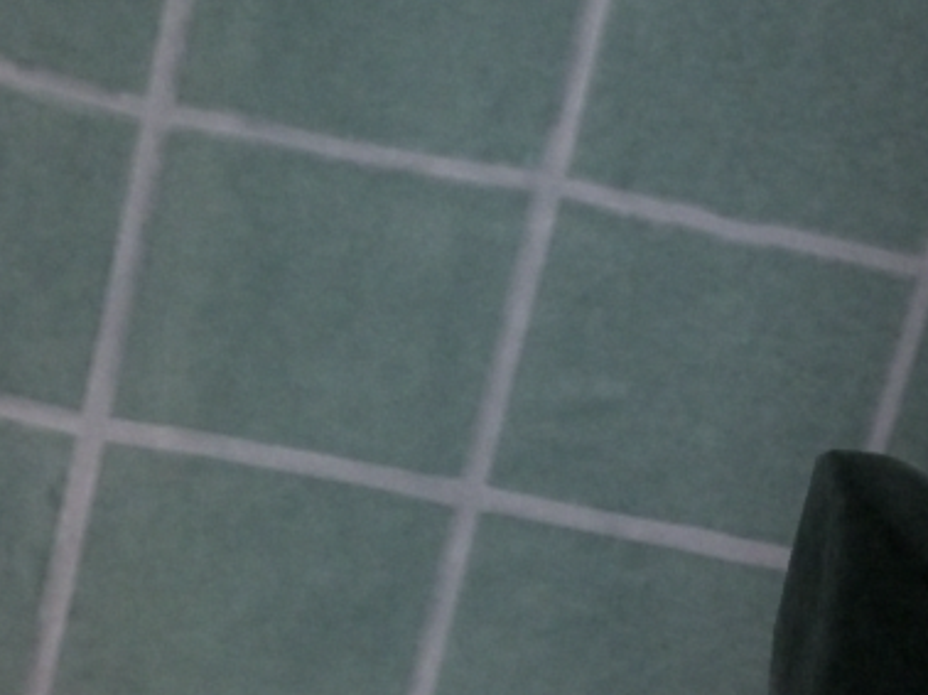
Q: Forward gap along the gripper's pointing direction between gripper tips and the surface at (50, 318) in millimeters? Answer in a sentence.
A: Ignoring sideways offset, the surface at (50, 318) is ahead of the fingertips along the gripper's axis by 85 mm.
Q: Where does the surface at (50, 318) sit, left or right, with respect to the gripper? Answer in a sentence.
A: For alignment with the surface at (50, 318), the direction of travel is left.
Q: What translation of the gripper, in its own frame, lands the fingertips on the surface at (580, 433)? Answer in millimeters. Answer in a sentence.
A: Move 26 mm to the right, 40 mm down and 84 mm forward.
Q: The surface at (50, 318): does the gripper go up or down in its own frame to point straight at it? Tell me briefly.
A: Move the gripper down.
